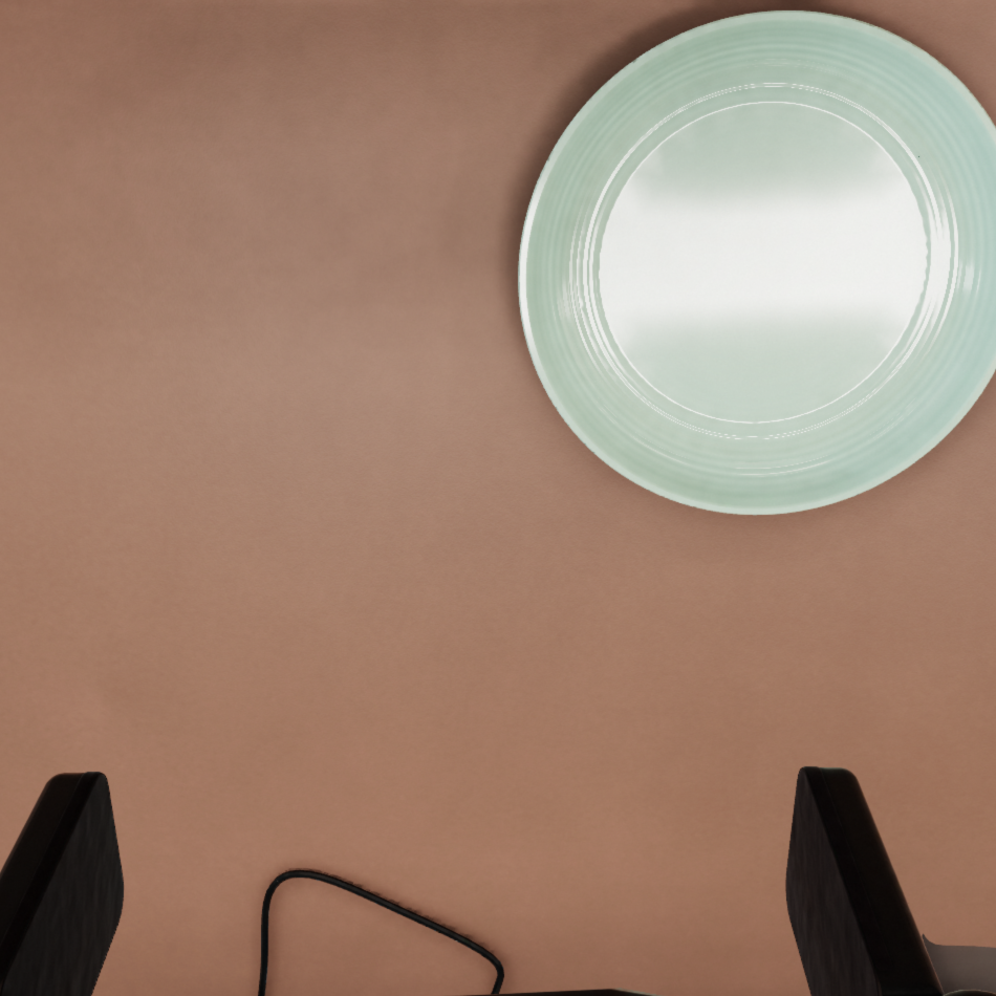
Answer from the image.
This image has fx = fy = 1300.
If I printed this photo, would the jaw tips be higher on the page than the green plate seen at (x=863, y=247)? No
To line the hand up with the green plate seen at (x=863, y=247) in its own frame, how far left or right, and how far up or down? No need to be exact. 6 inches right, then 1 inch down
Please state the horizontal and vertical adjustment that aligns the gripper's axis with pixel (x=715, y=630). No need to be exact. 4 inches right, then 8 inches down
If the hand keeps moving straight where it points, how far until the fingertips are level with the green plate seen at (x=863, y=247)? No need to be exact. Around 15 inches
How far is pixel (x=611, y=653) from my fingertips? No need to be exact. Around 17 inches
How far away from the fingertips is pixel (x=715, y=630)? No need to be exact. Around 17 inches
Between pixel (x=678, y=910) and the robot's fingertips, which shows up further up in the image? The robot's fingertips
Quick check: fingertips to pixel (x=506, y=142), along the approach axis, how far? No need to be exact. Around 16 inches
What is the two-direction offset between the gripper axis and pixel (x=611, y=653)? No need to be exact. 2 inches right, then 8 inches down
